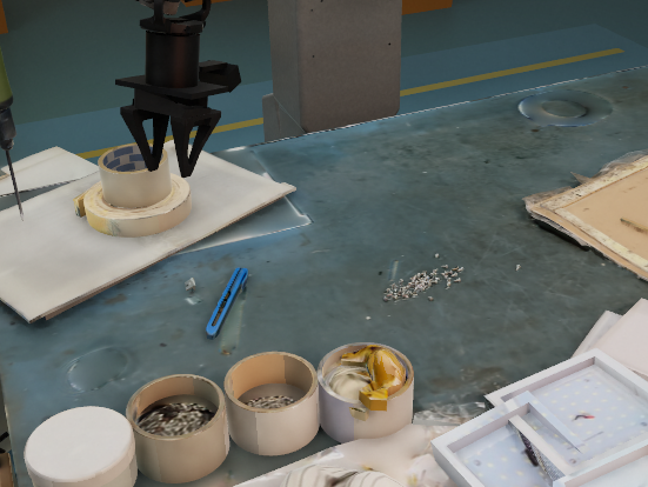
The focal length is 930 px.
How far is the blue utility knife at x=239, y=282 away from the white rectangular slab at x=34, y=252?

approx. 257 millimeters

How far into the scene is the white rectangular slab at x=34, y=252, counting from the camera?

approx. 1107 millimeters

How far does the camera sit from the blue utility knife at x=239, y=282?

approx. 1055 millimeters

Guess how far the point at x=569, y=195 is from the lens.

approx. 1198 millimeters

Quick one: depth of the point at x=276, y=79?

approx. 1632 millimeters

